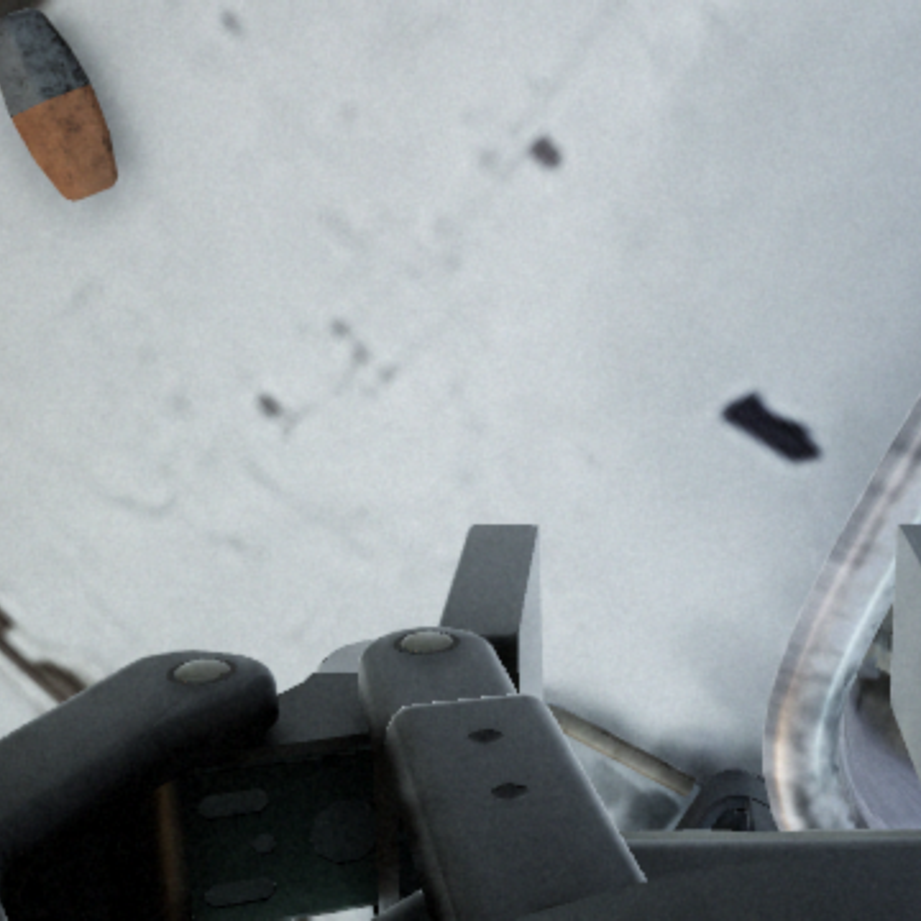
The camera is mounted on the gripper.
How far is the two-tone tapered cylinder from where the fingertips are? Answer: approximately 17.1 centimeters
On which side, left or right, of the fingers is point 602,218? Answer: left
How far away from the viewer does point 602,218 sit? Answer: approximately 30.2 centimeters
Would the jaws have to travel up or down in the wrist-cam image to be aimed directly at point 602,218? Answer: up
